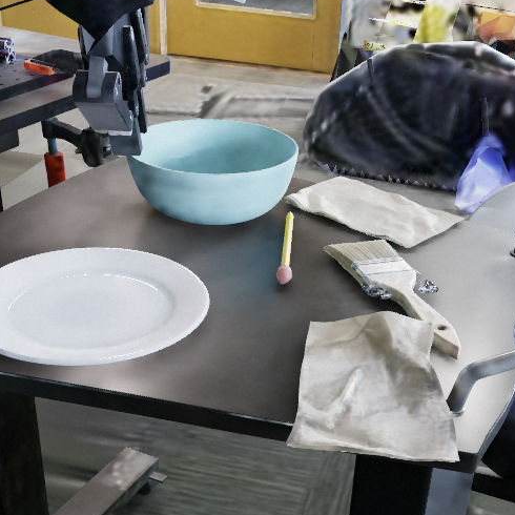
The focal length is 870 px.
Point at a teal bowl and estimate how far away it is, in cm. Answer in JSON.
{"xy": [232, 186], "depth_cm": 80.3}
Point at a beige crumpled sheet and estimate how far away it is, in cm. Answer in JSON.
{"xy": [369, 394], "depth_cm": 61.4}
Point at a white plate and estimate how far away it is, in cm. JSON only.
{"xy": [135, 316], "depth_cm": 69.2}
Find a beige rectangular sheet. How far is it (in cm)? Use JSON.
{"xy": [337, 206], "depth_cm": 91.7}
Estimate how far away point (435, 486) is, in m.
0.701
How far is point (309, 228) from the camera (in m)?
0.871
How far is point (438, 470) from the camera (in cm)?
69.4
